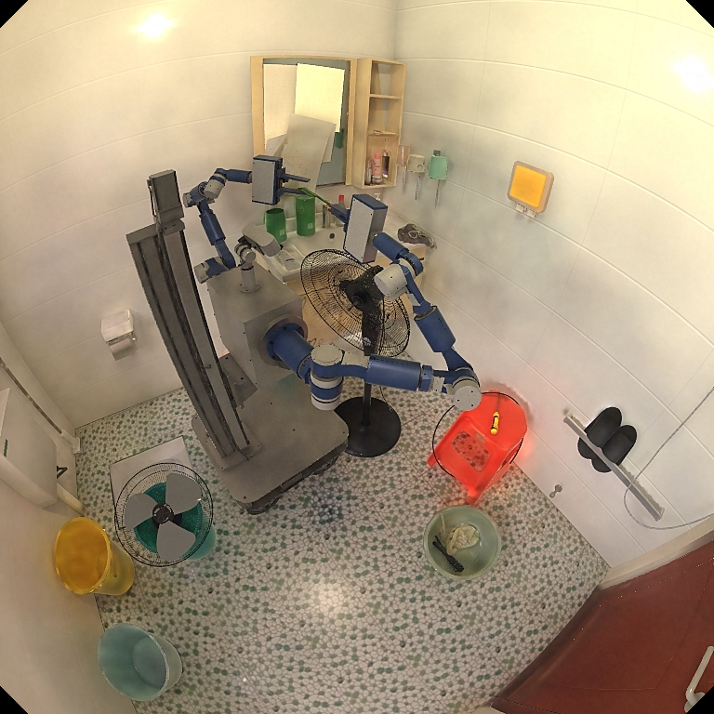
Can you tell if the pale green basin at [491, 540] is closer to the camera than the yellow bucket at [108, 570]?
No
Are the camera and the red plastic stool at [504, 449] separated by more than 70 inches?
No
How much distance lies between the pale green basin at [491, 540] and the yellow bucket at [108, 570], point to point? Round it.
About 65 inches
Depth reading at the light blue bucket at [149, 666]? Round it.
About 31 inches
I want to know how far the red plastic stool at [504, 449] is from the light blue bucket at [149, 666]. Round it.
About 72 inches
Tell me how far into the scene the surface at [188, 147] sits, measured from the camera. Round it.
About 44 inches
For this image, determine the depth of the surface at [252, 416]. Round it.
About 54 inches
